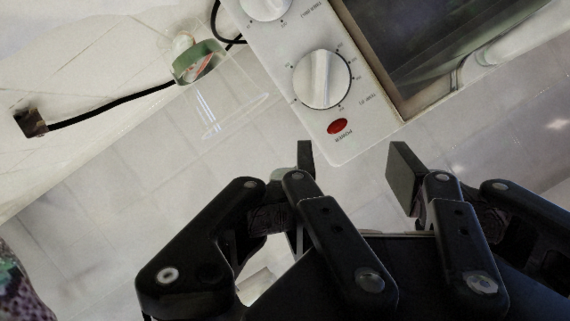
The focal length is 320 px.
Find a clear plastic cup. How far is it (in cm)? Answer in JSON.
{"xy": [211, 69], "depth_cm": 32.7}
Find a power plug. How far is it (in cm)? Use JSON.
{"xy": [30, 120], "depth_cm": 30.2}
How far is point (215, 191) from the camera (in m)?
0.553
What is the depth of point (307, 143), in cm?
16.1
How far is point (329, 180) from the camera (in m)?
0.542
